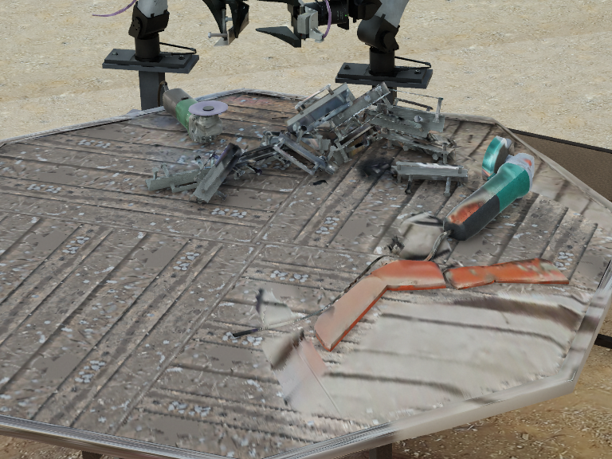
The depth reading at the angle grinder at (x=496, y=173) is 12.9 ft.
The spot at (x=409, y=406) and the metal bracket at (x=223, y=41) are 4.2 ft apart.
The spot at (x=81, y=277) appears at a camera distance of 12.1 ft.
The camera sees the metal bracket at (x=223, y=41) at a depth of 13.8 ft.
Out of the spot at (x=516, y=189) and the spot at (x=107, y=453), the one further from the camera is the spot at (x=516, y=189).
